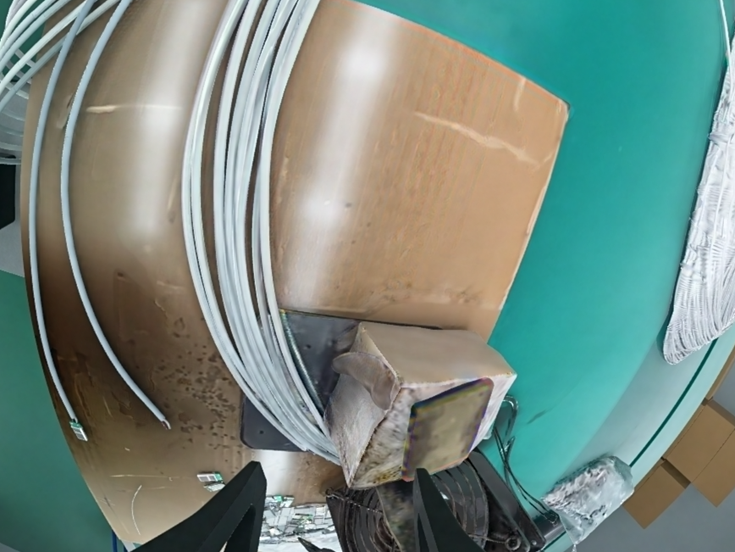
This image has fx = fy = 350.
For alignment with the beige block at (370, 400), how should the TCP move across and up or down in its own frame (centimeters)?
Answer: Right by 1.0 cm; down by 1.1 cm.
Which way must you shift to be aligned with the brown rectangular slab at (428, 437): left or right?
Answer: Right.
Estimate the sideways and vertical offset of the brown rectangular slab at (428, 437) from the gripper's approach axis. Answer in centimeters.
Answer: Right by 3.6 cm; down by 2.2 cm.
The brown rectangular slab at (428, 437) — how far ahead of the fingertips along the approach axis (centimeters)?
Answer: Roughly 3.7 cm.
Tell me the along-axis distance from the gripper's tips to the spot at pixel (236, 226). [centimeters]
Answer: Roughly 6.0 cm.
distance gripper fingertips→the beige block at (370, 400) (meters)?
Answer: Roughly 0.054 m.
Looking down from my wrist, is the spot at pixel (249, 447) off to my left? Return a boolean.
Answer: True
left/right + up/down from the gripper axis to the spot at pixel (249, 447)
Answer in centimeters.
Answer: Left by 6.7 cm; down by 7.6 cm.
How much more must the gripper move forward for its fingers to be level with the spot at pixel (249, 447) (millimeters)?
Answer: Roughly 68 mm.
